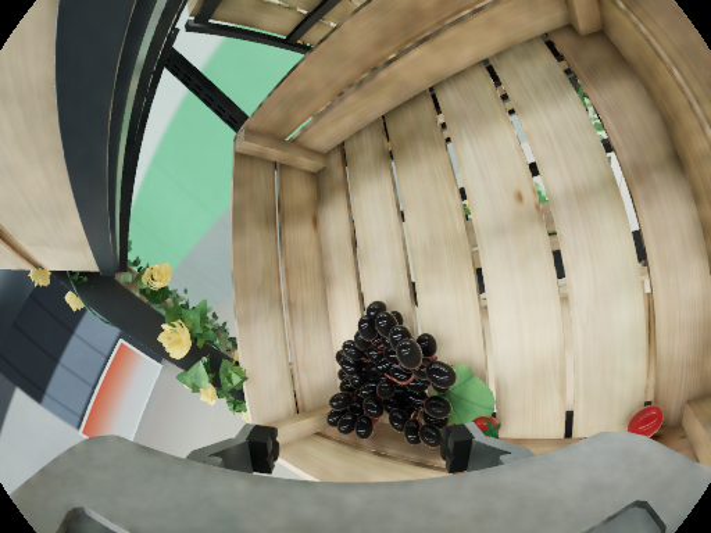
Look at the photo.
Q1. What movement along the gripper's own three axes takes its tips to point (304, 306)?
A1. left: 2.6 inches, up: 1.5 inches, forward: 9.5 inches

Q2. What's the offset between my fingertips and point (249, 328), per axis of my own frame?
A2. left: 4.7 inches, up: 0.7 inches, forward: 7.2 inches

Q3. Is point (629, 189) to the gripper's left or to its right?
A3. right

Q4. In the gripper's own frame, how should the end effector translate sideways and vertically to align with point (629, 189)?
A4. right: 8.3 inches, up: 5.6 inches

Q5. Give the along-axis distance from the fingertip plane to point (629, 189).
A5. about 0.9 inches

